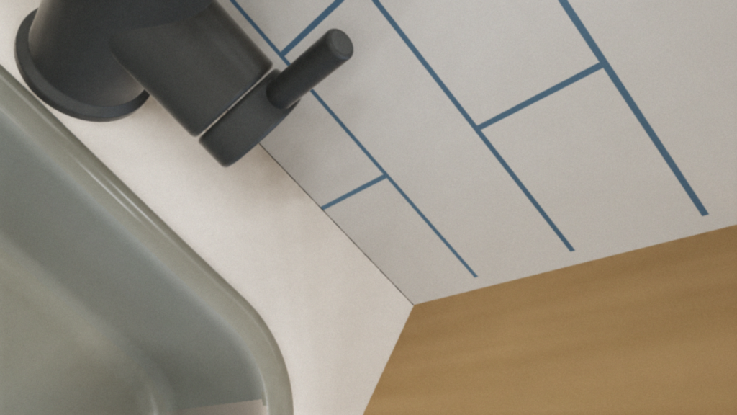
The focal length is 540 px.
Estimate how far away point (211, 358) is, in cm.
17.4
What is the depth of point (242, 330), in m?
0.161
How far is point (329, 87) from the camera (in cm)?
16.3
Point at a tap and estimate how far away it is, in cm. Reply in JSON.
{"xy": [241, 119], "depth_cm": 13.1}
